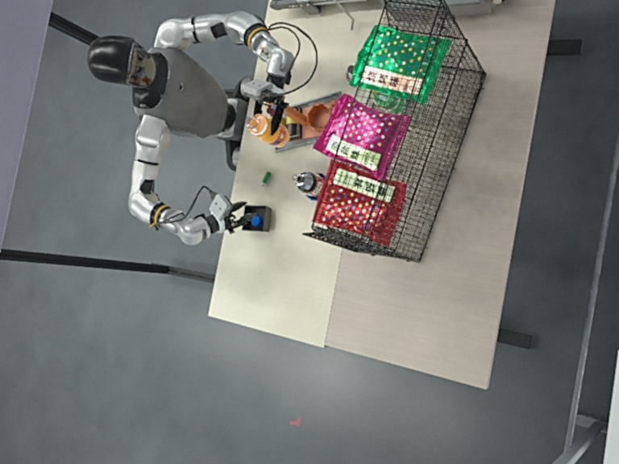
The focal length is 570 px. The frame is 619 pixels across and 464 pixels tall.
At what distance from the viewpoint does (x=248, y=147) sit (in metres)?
1.72

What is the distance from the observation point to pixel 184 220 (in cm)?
148.8

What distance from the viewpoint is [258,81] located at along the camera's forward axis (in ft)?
4.50

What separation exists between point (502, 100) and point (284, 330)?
0.82 metres

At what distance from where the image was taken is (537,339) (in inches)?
78.42

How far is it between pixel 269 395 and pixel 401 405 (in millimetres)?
605

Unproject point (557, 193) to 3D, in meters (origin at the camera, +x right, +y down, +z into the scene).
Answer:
(0.877, -0.136, 2.020)

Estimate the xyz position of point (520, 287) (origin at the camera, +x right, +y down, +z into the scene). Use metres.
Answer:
(0.754, 0.200, 2.041)

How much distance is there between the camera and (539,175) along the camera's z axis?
80.99 inches

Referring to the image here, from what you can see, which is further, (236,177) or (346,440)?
(346,440)

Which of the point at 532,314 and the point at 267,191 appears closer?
the point at 267,191

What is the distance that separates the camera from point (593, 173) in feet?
6.47

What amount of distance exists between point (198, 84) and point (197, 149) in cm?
131.0

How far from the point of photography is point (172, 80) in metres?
1.51

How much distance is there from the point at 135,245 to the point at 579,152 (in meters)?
2.14

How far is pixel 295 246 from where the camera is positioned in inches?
63.03

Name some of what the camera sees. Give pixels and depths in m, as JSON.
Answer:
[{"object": "black wire rack", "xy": [351, 246], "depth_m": 1.185}, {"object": "orange soda bottle", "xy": [258, 130], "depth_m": 1.399}]

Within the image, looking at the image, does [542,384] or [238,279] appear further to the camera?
[542,384]
